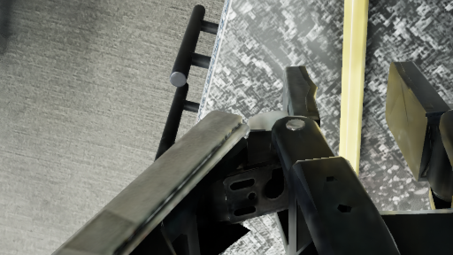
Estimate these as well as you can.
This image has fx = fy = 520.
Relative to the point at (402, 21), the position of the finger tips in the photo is lower.
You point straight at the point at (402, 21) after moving 2.4 cm to the right and 1.4 cm up.
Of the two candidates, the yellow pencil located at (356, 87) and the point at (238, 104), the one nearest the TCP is the yellow pencil located at (356, 87).
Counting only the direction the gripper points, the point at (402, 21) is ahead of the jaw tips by 2.9 cm.
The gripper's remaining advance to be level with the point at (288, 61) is 3.0 cm.
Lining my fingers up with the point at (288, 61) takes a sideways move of 1.6 cm to the left.
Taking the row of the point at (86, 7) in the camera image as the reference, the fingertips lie below it.
